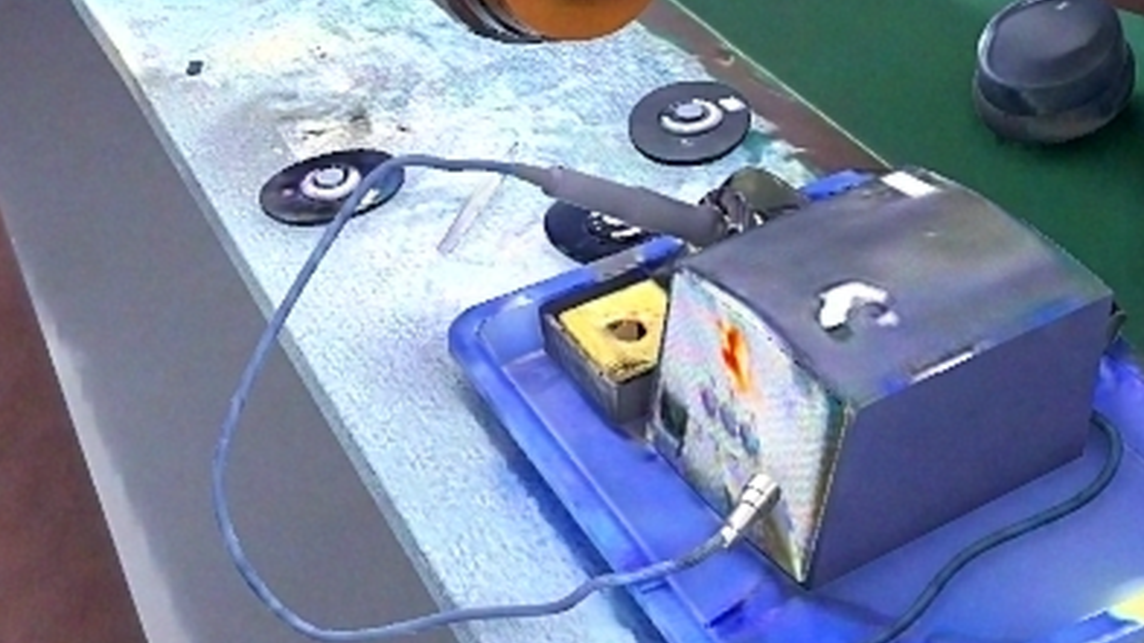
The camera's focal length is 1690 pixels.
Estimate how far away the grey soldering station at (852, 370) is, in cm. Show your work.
Actual size ≈ 20.9 cm
Edge pixels: (669, 462), (1076, 259)
Size in pixels = √((1076 - 669)² + (462 - 259)²) = 455 px
Distance from the camera = focal length × actual size / size in pixels = 1690 × 20.9 / 455 = 77.6 cm
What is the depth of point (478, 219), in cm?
106.7
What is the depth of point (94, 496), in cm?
129.0
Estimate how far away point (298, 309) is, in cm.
102.7
